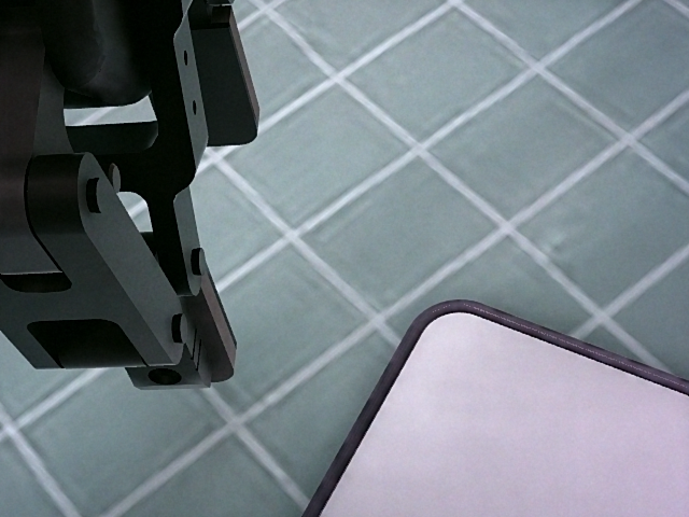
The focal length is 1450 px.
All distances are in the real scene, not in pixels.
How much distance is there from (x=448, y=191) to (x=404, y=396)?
0.235ft

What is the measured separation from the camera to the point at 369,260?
0.405 metres

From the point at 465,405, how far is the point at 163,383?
108 millimetres

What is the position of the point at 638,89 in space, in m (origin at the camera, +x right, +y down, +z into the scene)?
(0.087, -0.050, 0.430)

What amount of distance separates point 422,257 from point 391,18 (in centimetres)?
9.2

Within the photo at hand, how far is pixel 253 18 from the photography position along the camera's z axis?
46.3 cm

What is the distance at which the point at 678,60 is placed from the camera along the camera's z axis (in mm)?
434

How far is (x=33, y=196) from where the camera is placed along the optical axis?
0.643 ft

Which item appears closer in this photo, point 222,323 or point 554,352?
point 222,323

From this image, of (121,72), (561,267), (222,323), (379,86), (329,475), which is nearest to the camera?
(121,72)

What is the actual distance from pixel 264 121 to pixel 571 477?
149mm

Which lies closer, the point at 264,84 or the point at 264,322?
the point at 264,322

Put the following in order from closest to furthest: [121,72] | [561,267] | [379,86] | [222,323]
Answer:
[121,72] < [222,323] < [561,267] < [379,86]

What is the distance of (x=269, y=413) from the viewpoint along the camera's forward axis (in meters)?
0.381

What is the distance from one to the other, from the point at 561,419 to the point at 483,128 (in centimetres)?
10.2

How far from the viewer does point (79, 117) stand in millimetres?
447

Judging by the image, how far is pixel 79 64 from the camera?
0.210 meters

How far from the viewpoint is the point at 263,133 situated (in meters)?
0.435

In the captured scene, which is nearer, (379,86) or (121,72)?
(121,72)

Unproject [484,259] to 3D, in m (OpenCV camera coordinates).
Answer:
(0.039, 0.000, 0.401)

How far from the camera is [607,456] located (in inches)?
14.03

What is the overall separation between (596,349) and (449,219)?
0.062 metres

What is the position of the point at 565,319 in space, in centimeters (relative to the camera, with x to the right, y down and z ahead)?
(5.9, 1.6, 38.8)
